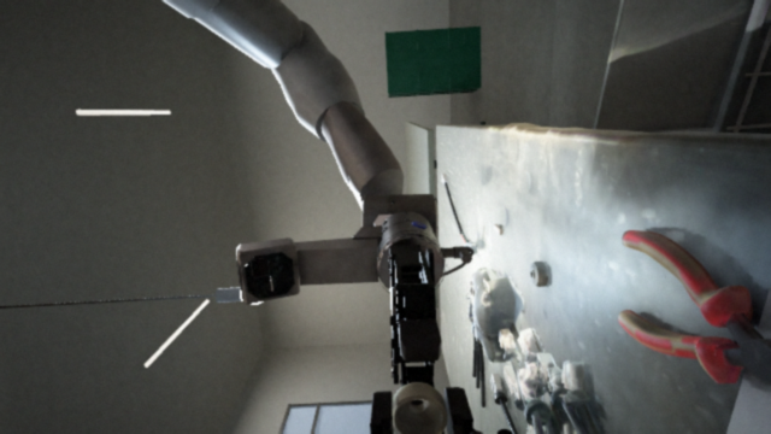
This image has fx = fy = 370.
[request] left or right for the red handled pliers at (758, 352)
[reply] Right
[request] How much does the wrist need to advance for the fingertips to be even with the red handled pliers? Don't use digits.
[reply] Six millimetres
